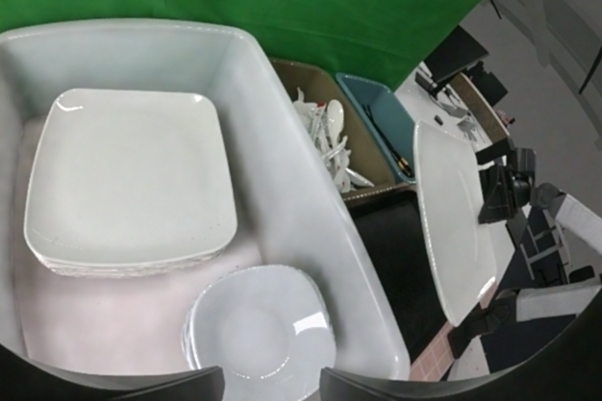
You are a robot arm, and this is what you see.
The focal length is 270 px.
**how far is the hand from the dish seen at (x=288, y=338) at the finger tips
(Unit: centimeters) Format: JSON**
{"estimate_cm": 15.9}

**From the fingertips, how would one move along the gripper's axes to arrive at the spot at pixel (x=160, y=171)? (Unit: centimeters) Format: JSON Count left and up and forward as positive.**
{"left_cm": 13.7, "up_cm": 5.2, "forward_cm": 22.3}

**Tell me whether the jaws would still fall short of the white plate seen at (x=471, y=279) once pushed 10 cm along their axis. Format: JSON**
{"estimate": true}

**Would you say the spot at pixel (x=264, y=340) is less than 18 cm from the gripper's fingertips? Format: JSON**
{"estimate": true}

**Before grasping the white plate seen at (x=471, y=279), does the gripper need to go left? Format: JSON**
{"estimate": false}

